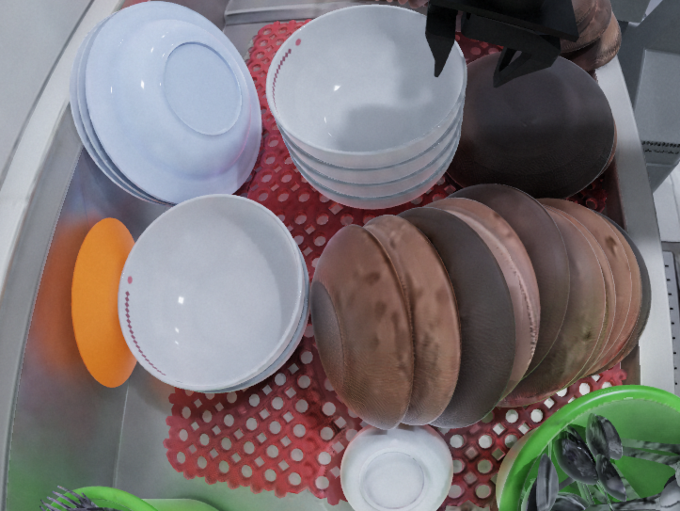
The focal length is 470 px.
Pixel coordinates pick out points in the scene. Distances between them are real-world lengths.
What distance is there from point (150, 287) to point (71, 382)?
12.0 centimetres

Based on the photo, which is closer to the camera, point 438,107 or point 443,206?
point 443,206

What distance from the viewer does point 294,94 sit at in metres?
0.425

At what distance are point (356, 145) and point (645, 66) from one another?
3.193 ft

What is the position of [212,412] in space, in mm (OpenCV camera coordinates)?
(-127, 156, 439)

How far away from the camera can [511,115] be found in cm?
44.7

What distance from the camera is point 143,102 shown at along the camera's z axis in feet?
1.252

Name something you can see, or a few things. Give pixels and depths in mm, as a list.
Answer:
- orange plate (113,241): 400 mm

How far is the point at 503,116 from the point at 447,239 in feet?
0.678

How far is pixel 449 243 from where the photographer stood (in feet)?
1.044

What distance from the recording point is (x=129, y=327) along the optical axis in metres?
0.389

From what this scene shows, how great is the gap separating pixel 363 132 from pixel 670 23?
96.1cm

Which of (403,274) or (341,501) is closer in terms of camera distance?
(403,274)

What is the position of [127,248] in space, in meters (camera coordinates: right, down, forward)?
(-0.206, -0.004, 0.427)

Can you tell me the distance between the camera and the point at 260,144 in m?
0.536

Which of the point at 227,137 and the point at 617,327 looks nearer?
the point at 617,327

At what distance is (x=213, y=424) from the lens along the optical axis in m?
0.435

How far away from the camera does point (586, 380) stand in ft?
1.293
